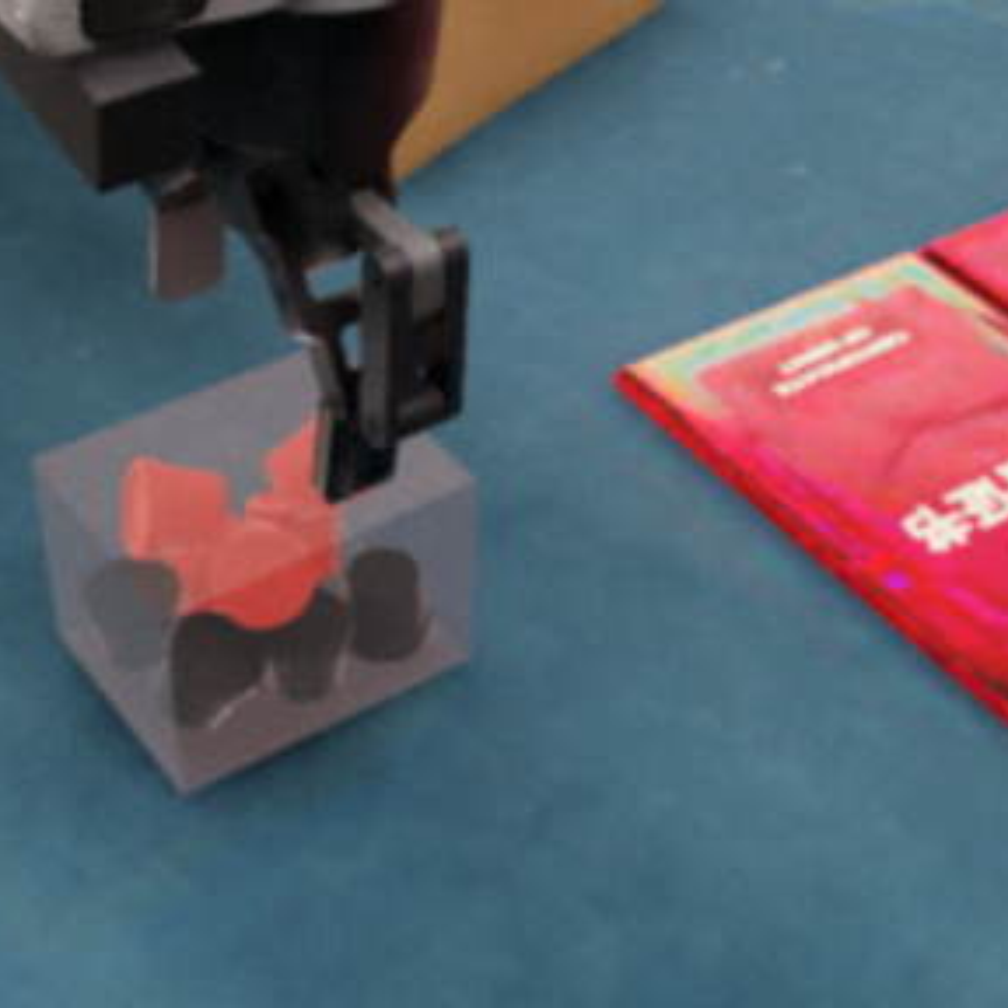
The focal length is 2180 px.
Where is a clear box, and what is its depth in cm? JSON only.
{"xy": [183, 603], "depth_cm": 62.2}
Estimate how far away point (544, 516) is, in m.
0.77
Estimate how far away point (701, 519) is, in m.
0.77
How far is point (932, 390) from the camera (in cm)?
82.2
